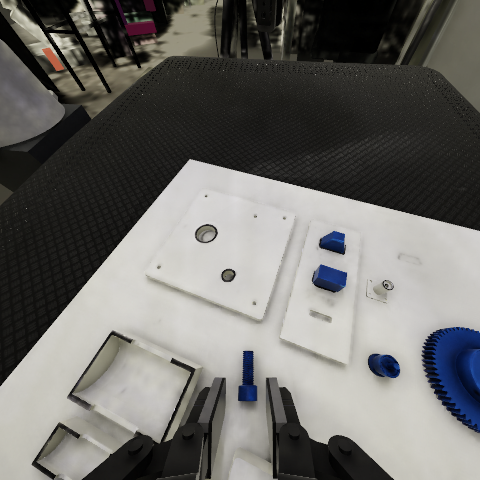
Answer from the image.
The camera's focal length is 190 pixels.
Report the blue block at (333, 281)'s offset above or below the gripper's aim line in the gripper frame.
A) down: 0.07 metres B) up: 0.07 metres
B) up: 0.07 metres
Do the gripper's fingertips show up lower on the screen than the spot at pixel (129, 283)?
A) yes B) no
A) yes
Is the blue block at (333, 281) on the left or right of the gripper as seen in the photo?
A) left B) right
B) right
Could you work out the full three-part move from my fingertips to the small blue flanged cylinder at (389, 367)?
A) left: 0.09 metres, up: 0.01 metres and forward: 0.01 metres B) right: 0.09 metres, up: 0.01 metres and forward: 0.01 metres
B) right: 0.09 metres, up: 0.01 metres and forward: 0.01 metres
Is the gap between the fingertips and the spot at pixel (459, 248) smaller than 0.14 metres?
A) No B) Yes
A) No
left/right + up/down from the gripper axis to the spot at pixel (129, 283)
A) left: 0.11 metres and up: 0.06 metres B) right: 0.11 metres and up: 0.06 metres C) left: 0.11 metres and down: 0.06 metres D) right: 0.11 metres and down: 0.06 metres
A) left: 0.11 metres and up: 0.06 metres
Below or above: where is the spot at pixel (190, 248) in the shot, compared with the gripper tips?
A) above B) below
A) above
